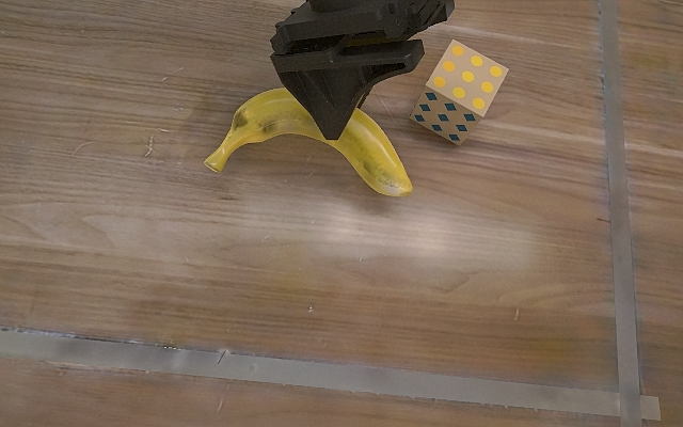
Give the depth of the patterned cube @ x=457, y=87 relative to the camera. approx. 34.7 cm
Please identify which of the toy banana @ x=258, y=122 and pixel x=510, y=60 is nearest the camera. the toy banana @ x=258, y=122
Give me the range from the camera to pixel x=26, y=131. approx. 36.1 cm
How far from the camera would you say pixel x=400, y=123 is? approx. 39.7 cm
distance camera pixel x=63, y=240 approx. 33.8 cm
